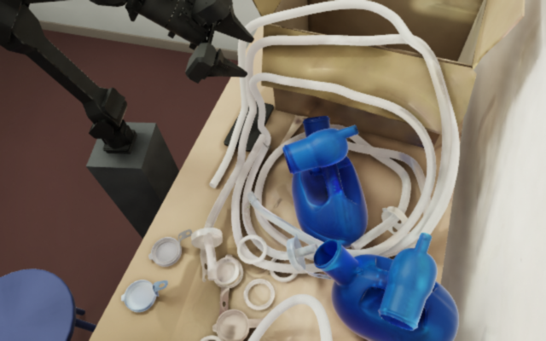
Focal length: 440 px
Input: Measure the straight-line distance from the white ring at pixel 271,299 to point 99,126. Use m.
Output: Best guess: 0.527 meters.
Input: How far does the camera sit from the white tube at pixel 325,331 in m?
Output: I'd say 0.622 meters.
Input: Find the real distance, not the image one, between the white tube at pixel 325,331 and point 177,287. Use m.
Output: Just about 0.362 meters.
